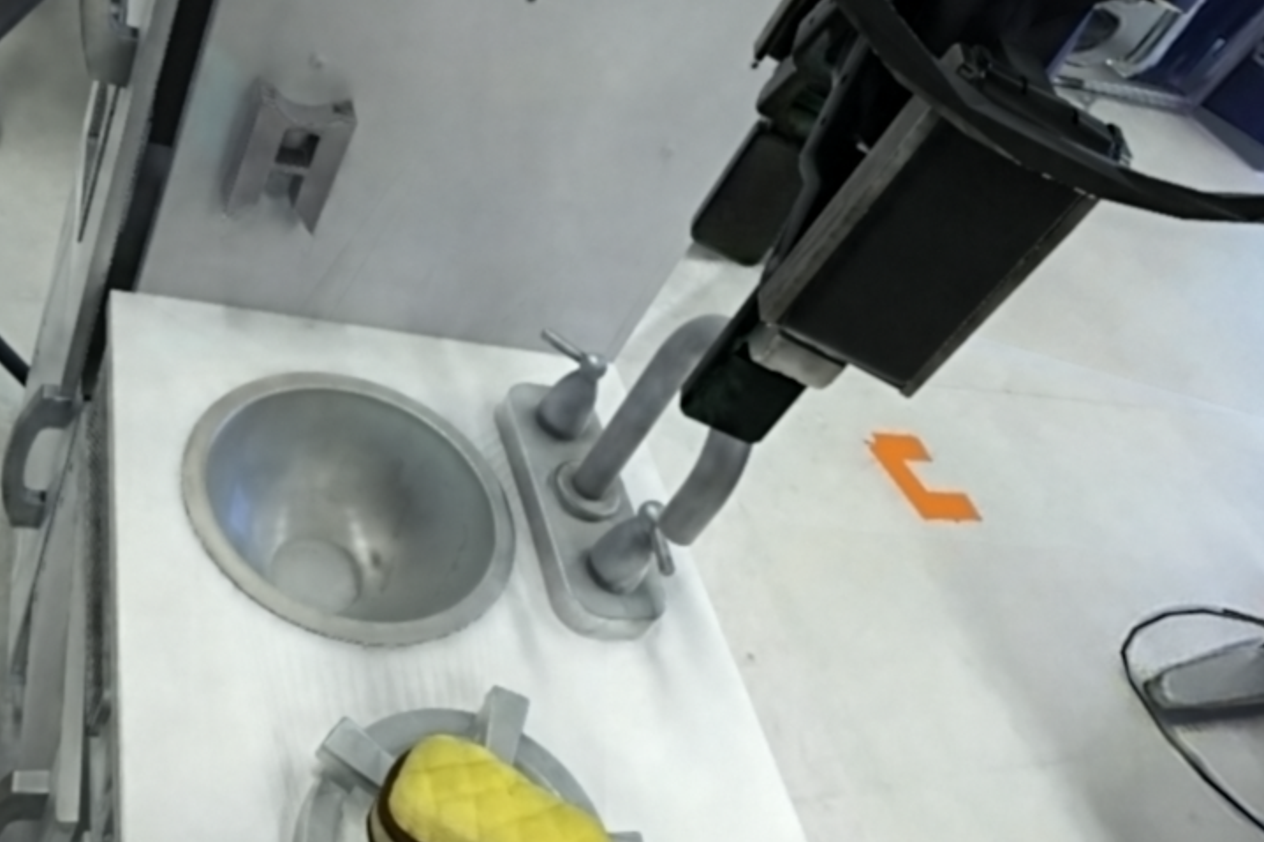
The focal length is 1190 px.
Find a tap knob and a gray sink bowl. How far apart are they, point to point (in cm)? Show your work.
Tap knob: at (573, 411), depth ≈ 63.4 cm
Gray sink bowl: at (381, 536), depth ≈ 63.8 cm
Offset across the image ≈ 12.2 cm
Depth offset = 63.8 − 63.4 = 0.4 cm
Straight-line distance = √(offset across the image² + depth offset²) = √(12.2² + 0.4²) = 12.2 cm
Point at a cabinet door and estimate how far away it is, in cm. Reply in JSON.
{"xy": [43, 756], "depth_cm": 58.3}
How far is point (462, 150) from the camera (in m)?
0.596
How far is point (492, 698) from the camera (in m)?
0.495
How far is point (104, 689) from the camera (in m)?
0.490
